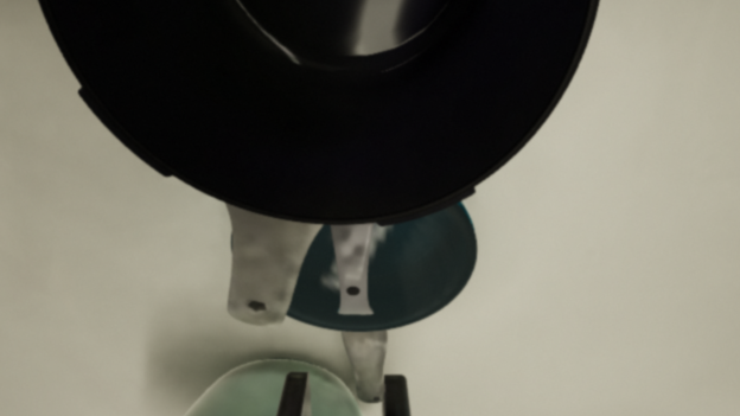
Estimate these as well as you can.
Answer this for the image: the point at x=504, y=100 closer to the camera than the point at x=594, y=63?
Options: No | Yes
Yes
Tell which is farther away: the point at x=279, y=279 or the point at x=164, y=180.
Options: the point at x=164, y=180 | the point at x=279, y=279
the point at x=164, y=180
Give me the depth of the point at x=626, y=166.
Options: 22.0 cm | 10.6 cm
22.0 cm
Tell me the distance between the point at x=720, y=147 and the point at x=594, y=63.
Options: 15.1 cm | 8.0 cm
8.0 cm
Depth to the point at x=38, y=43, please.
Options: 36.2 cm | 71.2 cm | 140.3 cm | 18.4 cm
18.4 cm
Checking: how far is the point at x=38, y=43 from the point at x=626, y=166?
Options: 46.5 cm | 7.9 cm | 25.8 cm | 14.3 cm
25.8 cm
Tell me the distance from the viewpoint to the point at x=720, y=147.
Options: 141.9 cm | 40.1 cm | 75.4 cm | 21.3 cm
21.3 cm
